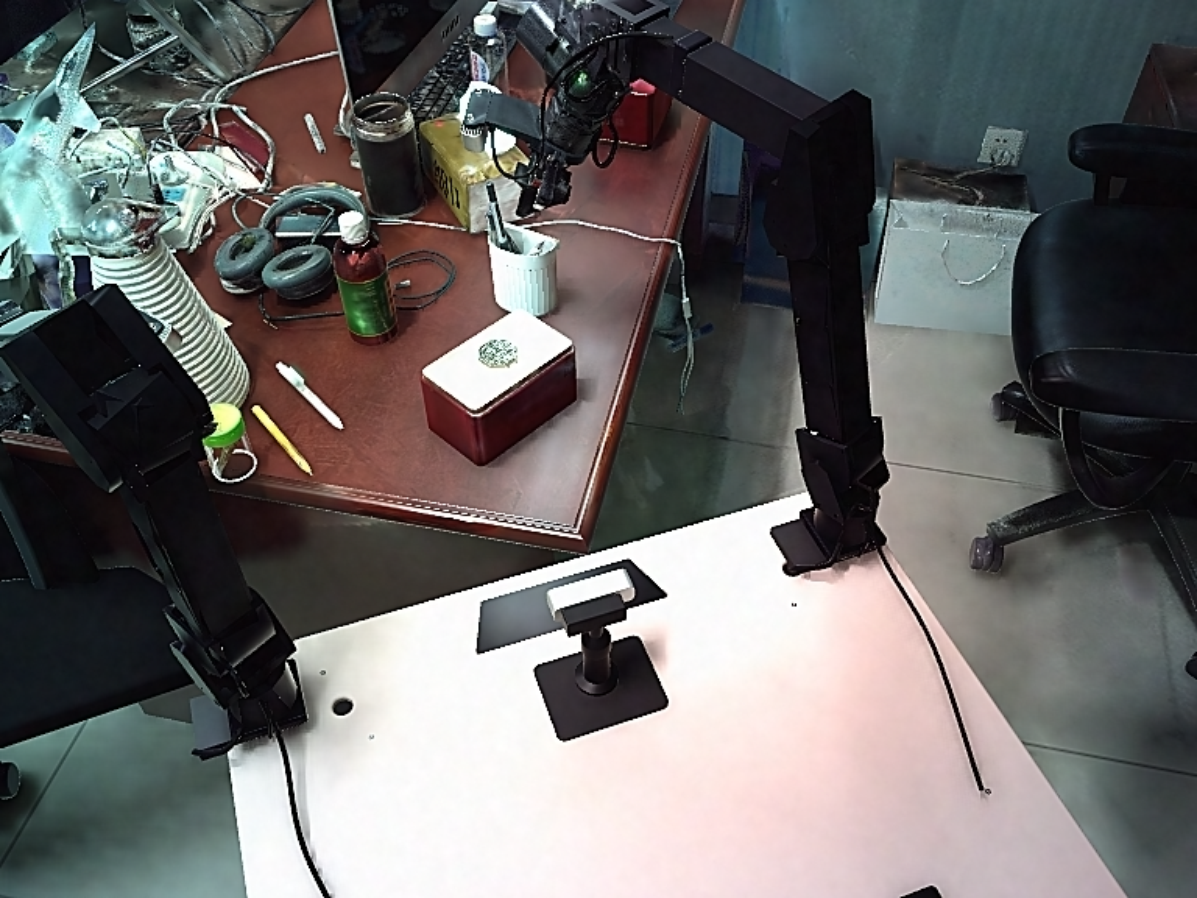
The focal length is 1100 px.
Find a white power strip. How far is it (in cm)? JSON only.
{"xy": [172, 184], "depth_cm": 153.8}
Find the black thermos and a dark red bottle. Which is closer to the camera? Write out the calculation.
Black thermos: pixel (379, 147), depth ≈ 145.6 cm
Dark red bottle: pixel (351, 273), depth ≈ 127.7 cm
Depths: 127.7 < 145.6
Closer to the camera: dark red bottle
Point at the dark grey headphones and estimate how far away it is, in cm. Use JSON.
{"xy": [303, 268], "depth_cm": 137.4}
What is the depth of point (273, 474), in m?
1.218
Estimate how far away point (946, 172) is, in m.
2.406
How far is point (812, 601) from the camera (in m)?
1.112
